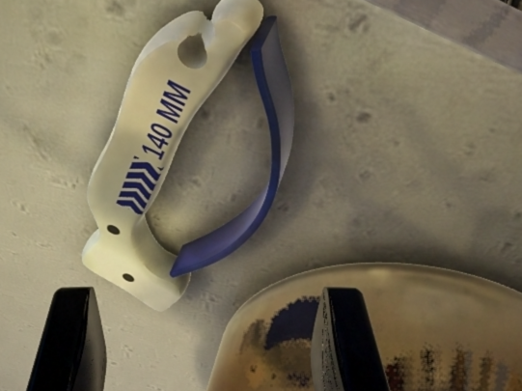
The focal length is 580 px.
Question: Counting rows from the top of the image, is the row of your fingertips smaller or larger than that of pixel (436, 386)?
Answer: The row number is smaller for the fingertips.

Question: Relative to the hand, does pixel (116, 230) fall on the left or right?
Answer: Easy: left.

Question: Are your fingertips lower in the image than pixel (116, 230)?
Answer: Yes.

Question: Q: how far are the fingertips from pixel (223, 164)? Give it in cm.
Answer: Something like 9.9cm.

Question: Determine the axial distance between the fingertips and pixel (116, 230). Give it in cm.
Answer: 9.5cm forward.

